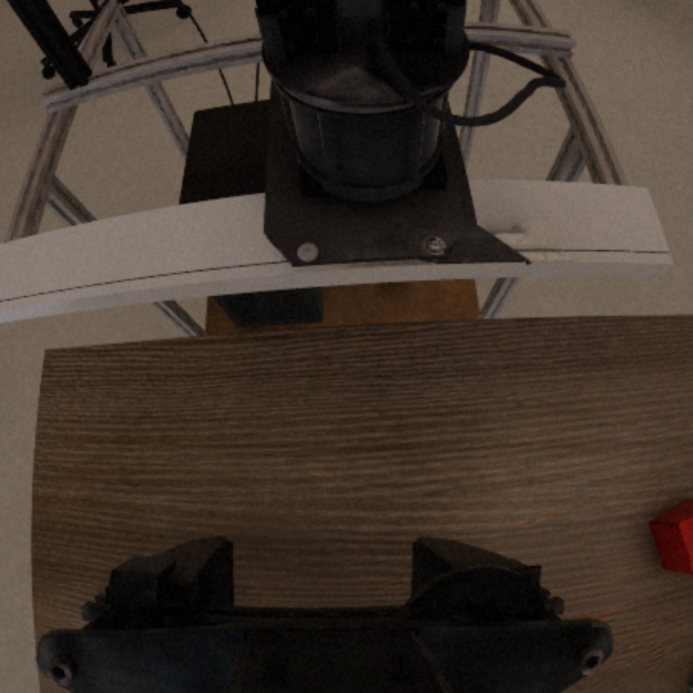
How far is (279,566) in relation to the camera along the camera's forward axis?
209mm

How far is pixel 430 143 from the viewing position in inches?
9.55

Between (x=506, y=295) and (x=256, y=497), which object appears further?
(x=506, y=295)

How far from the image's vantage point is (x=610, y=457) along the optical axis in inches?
8.50

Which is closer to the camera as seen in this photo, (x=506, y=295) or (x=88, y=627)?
(x=88, y=627)

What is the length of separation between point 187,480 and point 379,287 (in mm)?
664

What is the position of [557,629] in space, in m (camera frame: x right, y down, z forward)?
(0.037, 0.047, 0.065)

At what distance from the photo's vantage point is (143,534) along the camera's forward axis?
8.53 inches

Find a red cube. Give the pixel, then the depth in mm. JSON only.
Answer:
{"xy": [690, 554], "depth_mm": 170}

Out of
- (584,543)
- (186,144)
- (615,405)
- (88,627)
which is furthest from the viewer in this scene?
(186,144)

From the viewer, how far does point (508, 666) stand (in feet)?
0.208

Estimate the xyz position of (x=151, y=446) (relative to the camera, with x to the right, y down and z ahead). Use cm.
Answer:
(-10.3, 5.3, 23.1)

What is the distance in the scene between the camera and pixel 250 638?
0.197ft

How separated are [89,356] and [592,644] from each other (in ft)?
0.896

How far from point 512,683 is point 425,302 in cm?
79.3

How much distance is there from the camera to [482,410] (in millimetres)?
228

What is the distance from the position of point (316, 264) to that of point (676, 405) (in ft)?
0.726

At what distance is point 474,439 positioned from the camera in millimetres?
224
